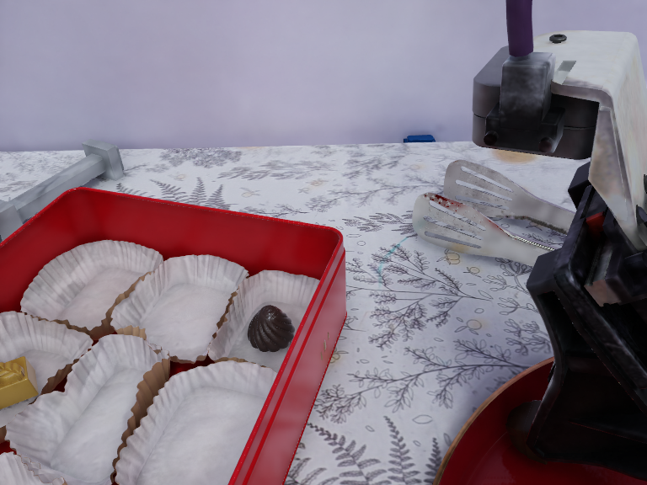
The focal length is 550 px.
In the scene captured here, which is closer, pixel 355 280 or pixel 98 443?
pixel 98 443

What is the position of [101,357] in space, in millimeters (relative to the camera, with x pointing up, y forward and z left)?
(-67, 321, 129)

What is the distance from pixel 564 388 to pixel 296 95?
0.395m

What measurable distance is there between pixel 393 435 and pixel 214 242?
170 mm

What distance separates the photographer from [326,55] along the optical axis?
51.5 cm

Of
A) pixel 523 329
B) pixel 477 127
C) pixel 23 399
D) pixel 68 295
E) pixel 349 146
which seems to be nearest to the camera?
pixel 477 127

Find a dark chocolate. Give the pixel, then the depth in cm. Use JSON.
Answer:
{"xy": [278, 333], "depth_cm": 33.2}

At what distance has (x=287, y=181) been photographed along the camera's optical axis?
0.500 m

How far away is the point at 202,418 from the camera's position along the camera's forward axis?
30.1 centimetres

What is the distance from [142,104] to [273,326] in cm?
31.5

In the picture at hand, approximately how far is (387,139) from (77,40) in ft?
1.010

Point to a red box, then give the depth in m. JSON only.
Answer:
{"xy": [284, 414], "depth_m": 0.254}

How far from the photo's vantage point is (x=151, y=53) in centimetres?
50.9

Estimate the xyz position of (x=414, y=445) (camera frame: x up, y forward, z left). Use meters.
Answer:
(-0.106, 0.288, -0.048)

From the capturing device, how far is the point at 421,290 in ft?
1.253

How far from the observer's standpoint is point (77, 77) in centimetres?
52.0

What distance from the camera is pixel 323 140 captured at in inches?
22.37

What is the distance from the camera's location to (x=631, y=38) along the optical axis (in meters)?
0.188
